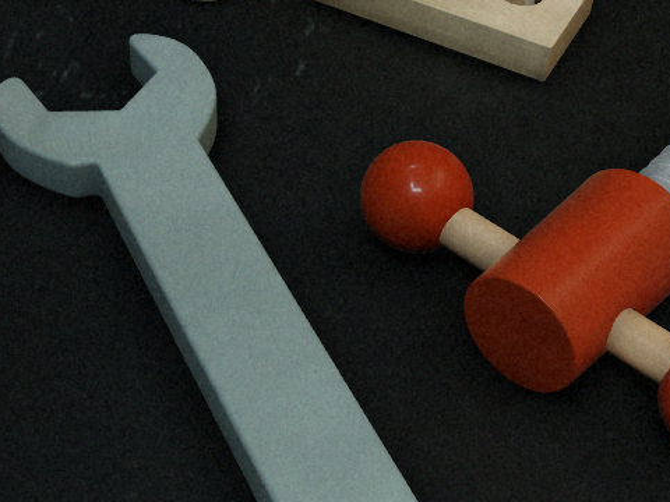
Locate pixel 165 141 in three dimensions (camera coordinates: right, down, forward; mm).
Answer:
(-33, -21, 243)

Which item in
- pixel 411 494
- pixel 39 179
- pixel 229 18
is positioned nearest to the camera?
pixel 411 494

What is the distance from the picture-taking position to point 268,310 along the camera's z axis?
215 millimetres

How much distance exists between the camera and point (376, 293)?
23.3 centimetres

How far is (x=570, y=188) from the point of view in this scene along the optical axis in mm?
255

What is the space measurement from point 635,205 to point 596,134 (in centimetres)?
5.4

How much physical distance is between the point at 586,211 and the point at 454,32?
7.8cm

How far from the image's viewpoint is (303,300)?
0.756 ft

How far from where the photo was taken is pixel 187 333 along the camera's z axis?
0.691 ft

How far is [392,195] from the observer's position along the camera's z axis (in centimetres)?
22.4

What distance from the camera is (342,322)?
227 mm

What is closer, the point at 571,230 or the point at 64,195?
the point at 571,230

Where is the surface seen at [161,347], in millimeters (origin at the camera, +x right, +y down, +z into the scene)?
(-30, 17, 221)

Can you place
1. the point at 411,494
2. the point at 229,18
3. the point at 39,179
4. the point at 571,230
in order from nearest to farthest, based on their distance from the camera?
the point at 411,494
the point at 571,230
the point at 39,179
the point at 229,18

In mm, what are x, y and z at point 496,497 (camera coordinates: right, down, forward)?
(26, 40, 204)

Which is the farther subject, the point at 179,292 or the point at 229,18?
the point at 229,18

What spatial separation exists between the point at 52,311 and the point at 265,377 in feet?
0.15

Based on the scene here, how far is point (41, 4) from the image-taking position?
0.29 metres

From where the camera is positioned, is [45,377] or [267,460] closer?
[267,460]

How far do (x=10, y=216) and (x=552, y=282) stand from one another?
0.342 feet

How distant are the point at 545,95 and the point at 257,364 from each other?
104 millimetres

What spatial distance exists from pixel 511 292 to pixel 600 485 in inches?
1.37

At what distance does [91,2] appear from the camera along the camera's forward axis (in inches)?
11.40
